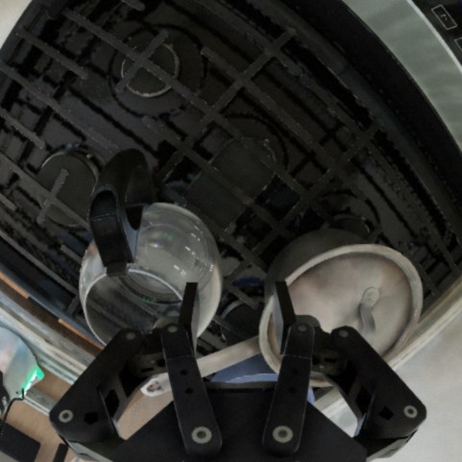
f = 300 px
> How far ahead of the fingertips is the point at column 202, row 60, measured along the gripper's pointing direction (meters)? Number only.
0.260
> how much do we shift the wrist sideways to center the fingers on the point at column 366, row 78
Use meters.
right by 0.170
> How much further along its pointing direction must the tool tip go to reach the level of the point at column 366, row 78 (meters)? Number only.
0.237
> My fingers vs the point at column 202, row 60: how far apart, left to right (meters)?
left by 0.039
